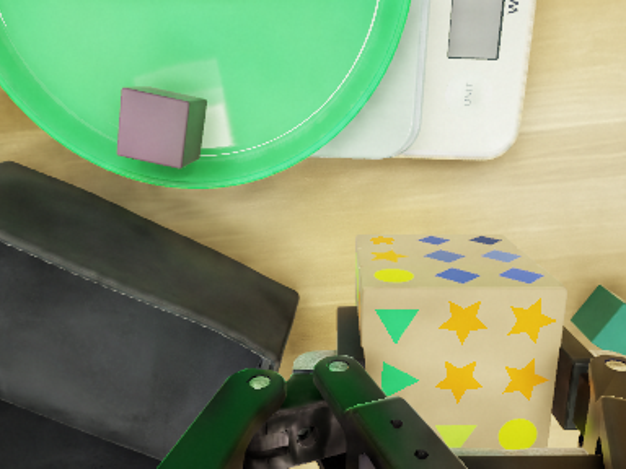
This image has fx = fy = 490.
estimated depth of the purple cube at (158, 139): 0.19 m
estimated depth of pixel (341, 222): 0.25 m
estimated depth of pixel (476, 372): 0.14 m
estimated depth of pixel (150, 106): 0.19 m
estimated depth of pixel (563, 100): 0.23 m
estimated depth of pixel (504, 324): 0.13 m
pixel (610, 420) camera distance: 0.09 m
